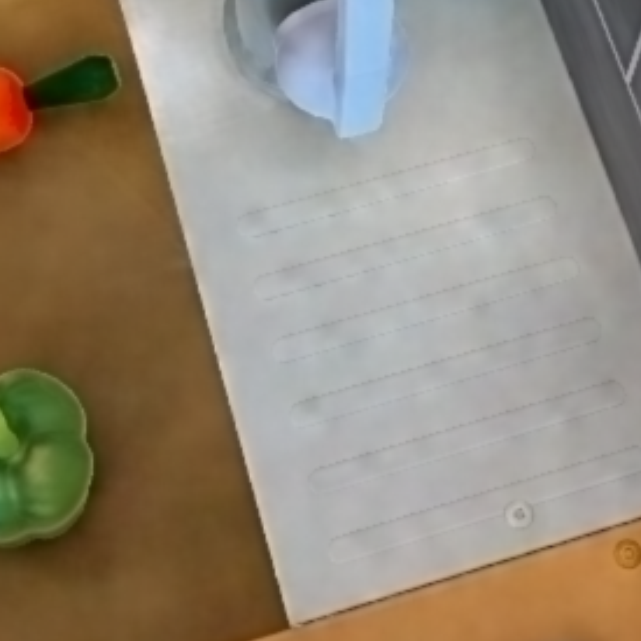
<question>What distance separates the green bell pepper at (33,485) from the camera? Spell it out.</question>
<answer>four hundred sixty-seven millimetres</answer>
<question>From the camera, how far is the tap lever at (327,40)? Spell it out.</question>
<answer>three hundred eighty-four millimetres</answer>
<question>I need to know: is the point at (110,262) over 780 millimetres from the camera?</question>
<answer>no</answer>
